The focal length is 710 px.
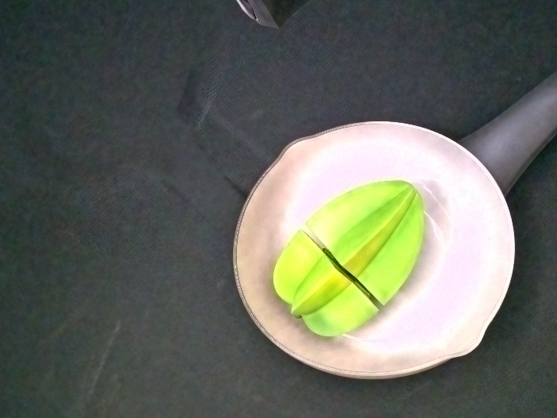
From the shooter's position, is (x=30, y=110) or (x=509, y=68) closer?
(x=509, y=68)

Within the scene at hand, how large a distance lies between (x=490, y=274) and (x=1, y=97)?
0.30 m

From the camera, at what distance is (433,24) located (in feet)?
1.26

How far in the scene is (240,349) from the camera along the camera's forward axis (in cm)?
33.5

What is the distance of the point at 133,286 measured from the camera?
36.0cm

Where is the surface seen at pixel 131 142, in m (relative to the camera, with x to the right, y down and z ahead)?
(-0.082, -0.037, 0.395)

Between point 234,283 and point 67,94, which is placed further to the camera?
point 67,94

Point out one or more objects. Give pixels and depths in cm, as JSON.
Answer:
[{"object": "green toy star fruit", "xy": [345, 307], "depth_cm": 30.5}]

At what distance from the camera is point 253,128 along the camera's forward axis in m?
0.38

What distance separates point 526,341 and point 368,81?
0.512 ft

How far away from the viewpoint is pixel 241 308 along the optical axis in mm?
343

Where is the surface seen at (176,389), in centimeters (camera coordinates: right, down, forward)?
(-4.8, 8.5, 33.4)

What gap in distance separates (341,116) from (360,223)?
87 millimetres

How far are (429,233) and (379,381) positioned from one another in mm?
73

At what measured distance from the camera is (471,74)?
366 millimetres

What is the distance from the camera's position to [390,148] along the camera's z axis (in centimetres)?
34.2

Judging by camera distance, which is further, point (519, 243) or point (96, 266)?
point (96, 266)

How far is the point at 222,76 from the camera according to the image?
1.312ft
